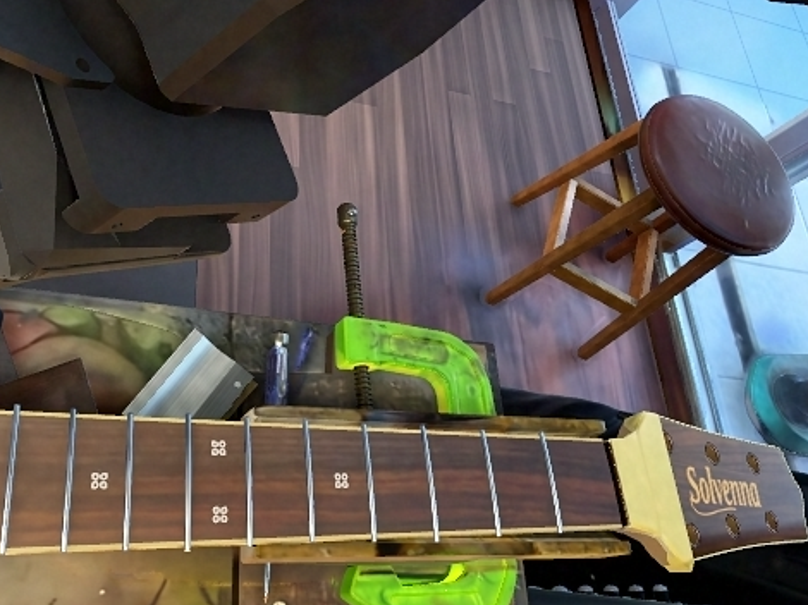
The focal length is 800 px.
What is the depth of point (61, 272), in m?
0.179
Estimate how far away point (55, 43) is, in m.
0.161
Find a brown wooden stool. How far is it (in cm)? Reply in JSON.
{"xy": [734, 198], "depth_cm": 131.5}
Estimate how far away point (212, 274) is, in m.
1.495
